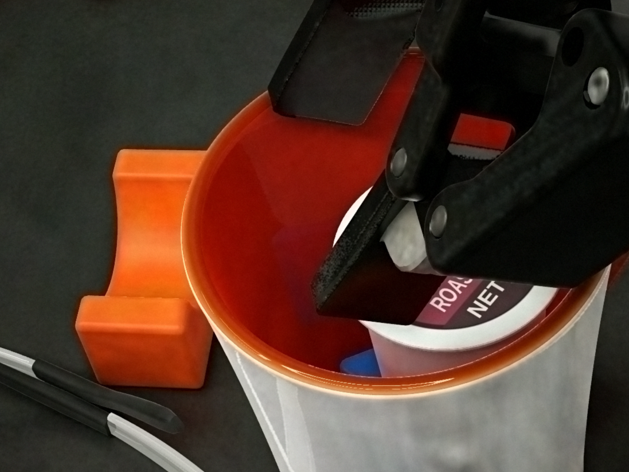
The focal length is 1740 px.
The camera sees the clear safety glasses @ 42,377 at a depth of 18 in.
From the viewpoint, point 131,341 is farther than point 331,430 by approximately 4 in.
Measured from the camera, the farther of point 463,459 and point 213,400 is point 213,400.
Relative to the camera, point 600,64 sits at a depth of 10 in.
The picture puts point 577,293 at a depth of 13 in.
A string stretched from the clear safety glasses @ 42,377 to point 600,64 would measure 10 in.
